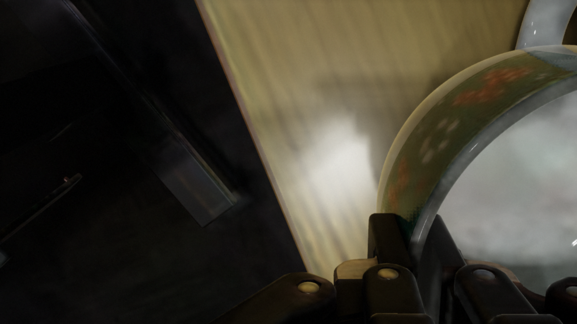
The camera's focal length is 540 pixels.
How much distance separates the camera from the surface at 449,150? Close to 0.143 m.
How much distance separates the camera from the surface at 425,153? Close to 0.156 m.
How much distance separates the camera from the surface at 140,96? Close to 0.893 m.
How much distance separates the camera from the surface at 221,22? Close to 0.230 m.
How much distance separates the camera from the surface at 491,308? Close to 0.109 m.
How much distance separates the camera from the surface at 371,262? Close to 0.141 m.
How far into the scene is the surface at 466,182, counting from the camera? Approximately 0.224 m.
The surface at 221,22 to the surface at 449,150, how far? Just about 0.125 m.
